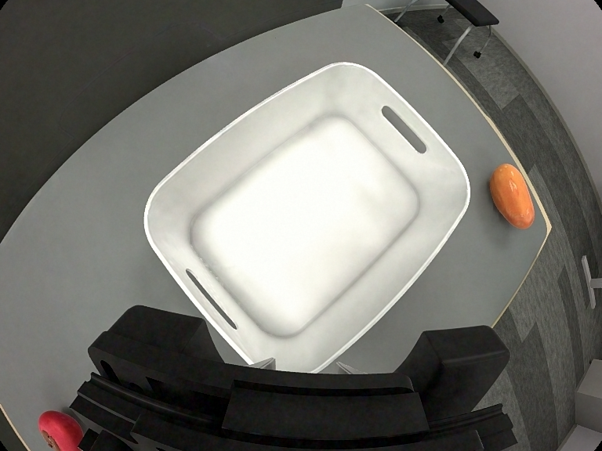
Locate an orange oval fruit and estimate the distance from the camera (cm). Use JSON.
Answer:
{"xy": [502, 183], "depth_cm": 28.7}

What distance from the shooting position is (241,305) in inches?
10.49

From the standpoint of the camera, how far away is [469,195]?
8.64 inches

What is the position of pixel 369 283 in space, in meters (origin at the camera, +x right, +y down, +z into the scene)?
(0.070, 0.060, 0.251)

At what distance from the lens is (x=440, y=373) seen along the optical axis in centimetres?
3.7

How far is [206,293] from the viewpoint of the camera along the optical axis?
0.267 metres

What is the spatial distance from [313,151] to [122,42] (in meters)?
0.426

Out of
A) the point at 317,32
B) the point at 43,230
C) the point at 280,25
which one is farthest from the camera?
the point at 280,25

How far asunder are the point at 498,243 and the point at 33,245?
741 mm

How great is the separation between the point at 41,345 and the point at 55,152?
1.351 feet

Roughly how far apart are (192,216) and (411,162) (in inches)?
10.48

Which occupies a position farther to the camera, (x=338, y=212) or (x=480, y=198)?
(x=480, y=198)

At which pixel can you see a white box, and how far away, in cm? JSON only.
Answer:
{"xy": [343, 197], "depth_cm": 30.0}

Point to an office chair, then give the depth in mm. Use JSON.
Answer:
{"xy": [472, 15], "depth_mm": 930}

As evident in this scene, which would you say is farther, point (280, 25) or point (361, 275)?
point (280, 25)

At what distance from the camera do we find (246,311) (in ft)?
0.872

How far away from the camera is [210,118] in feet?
0.994

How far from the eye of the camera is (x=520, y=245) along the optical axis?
1.065 ft

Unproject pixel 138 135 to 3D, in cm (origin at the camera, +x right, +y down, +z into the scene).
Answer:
(-22.6, -12.5, 28.9)

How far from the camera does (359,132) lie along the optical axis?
318 mm
